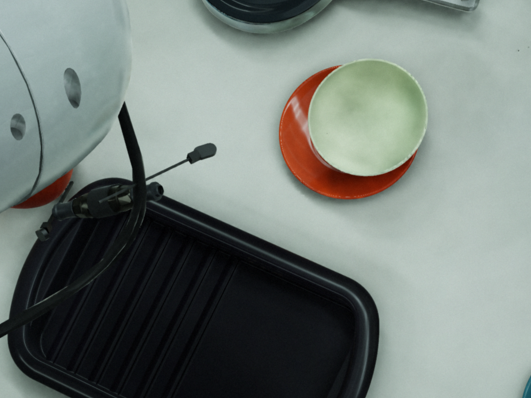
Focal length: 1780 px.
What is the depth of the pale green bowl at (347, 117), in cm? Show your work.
Physical span ≈ 8.1 cm
Opposite edges: (308, 117), (427, 117)
Apparent span = 427 - 308 = 119 px
Distance = focal length · physical span / apparent span = 1780 · 8.1 / 119 = 121.2 cm
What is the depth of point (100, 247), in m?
1.271
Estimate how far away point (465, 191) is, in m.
1.228
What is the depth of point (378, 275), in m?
1.228
